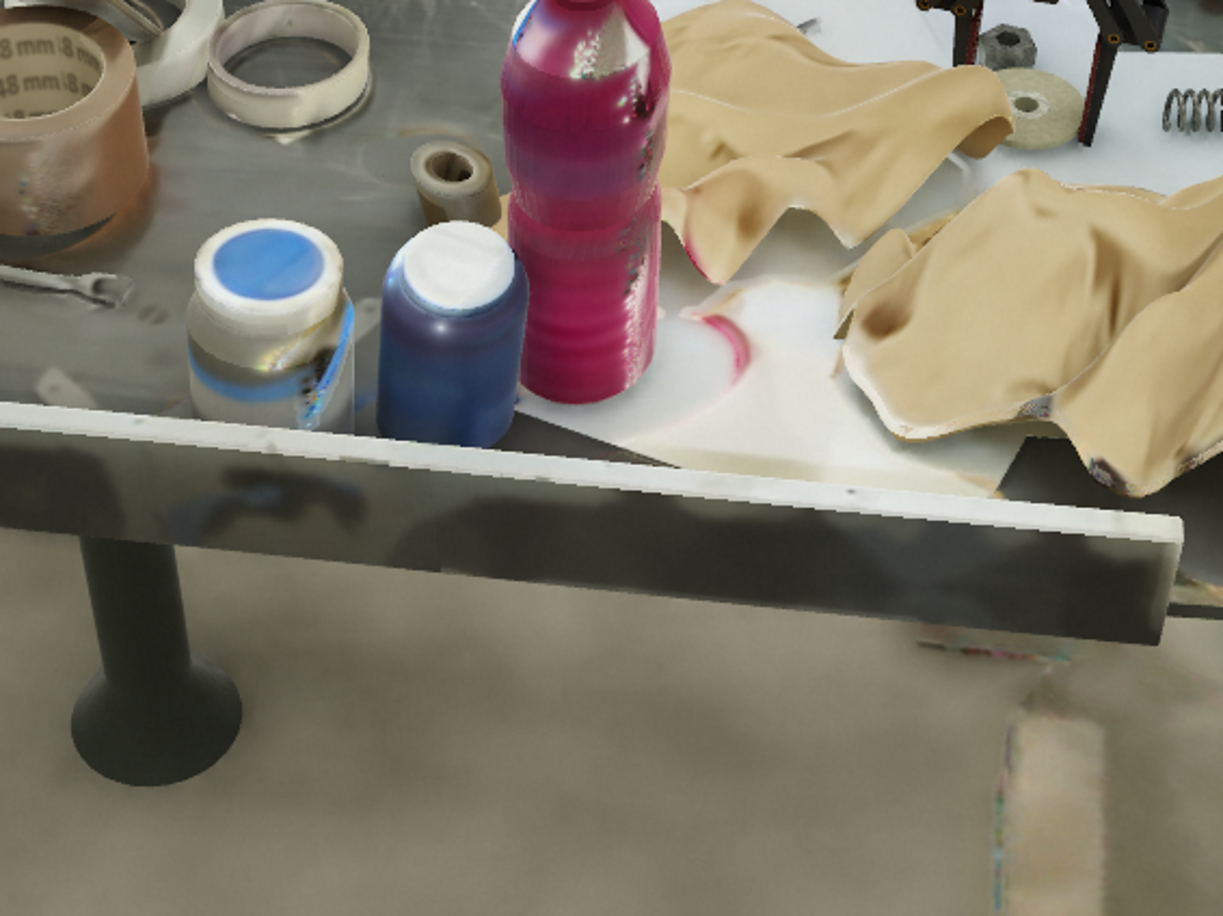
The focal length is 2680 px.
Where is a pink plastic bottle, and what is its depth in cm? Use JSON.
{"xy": [601, 52], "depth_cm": 121.2}
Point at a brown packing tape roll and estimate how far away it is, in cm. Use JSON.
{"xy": [37, 87], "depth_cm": 149.3}
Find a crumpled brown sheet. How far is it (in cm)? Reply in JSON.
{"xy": [720, 182], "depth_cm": 139.5}
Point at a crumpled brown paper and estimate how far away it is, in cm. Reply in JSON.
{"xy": [1087, 331], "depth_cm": 132.4}
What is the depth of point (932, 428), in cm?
132.5
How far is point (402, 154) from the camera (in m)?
1.508
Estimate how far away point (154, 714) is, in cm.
212.5
